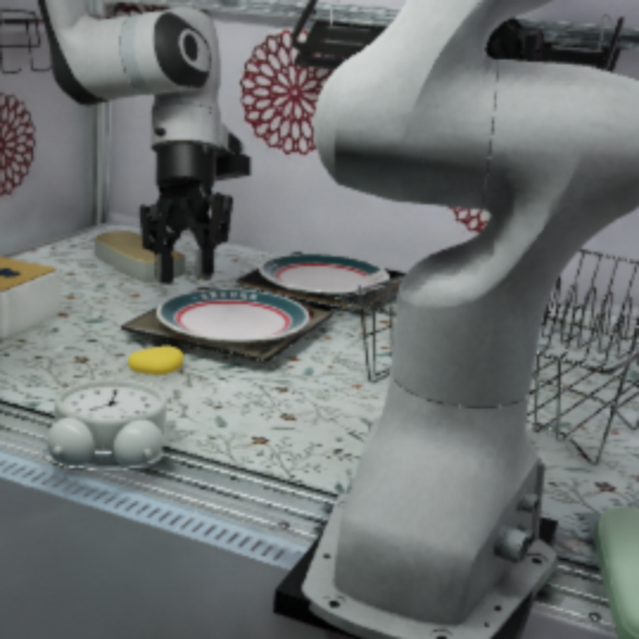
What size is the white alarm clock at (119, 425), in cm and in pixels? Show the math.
True size ≈ 10.4 cm
Edge pixels: (54, 425), (166, 425)
Apparent size = 166 − 54 = 112 px
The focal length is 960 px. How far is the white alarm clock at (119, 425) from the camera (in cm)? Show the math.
Depth = focal length × true size / apparent size = 960 × 10.4 / 112 = 89.1 cm
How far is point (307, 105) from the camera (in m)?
1.633
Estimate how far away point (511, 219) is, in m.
0.676
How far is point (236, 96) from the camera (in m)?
1.678
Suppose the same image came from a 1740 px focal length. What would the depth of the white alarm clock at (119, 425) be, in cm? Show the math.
Depth = focal length × true size / apparent size = 1740 × 10.4 / 112 = 161.6 cm
